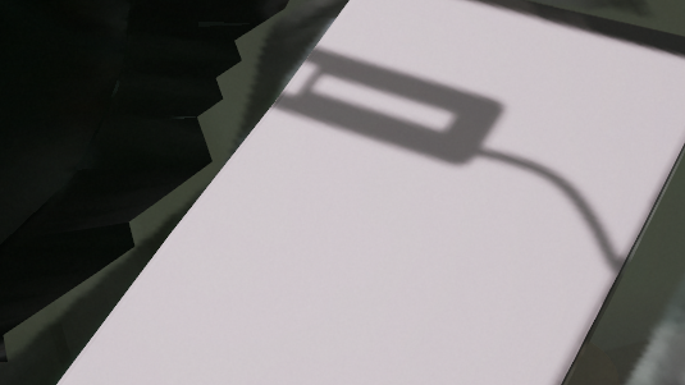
less depth (the spot at x=217, y=344 vs the spot at x=619, y=152): the spot at x=217, y=344
Distance (the spot at x=223, y=188, the phone near x=410, y=156): 3.0cm
the phone near x=410, y=156 z distance from camera: 23.7cm
range to the spot at x=342, y=256: 22.3cm
viewer distance to the spot at x=488, y=278: 22.4cm
direct distance the spot at x=457, y=372–the spot at x=488, y=278: 1.8cm
the spot at x=619, y=152 to the spot at x=391, y=294 straight line: 4.8cm
the spot at x=457, y=372 z distance from camera: 21.3cm
